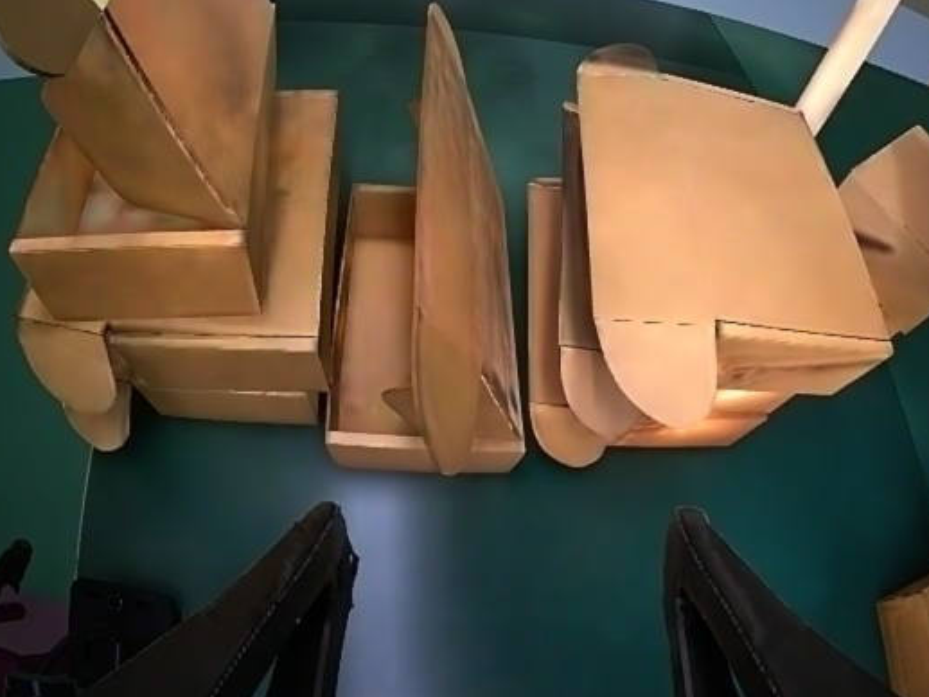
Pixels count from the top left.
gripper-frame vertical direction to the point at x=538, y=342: down
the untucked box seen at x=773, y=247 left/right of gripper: right
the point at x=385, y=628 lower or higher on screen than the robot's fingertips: lower
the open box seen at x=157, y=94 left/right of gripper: left
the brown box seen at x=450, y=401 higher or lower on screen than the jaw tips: higher
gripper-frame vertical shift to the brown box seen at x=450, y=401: 4.1 cm down
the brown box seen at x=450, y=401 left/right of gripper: left
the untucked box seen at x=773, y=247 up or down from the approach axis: down
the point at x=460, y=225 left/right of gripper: left
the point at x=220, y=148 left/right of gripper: left
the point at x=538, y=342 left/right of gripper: right
